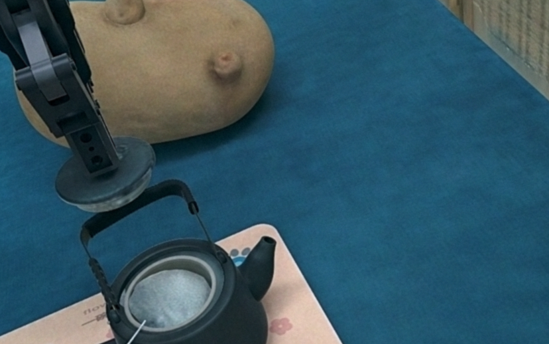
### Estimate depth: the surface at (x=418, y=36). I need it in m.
0.654m

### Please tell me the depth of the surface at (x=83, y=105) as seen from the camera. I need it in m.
0.330m

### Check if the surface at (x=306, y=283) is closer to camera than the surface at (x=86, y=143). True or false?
false

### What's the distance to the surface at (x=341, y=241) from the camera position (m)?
0.479m

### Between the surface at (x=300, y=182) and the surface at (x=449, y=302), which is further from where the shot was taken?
the surface at (x=300, y=182)

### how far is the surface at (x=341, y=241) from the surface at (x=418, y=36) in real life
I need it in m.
0.264m

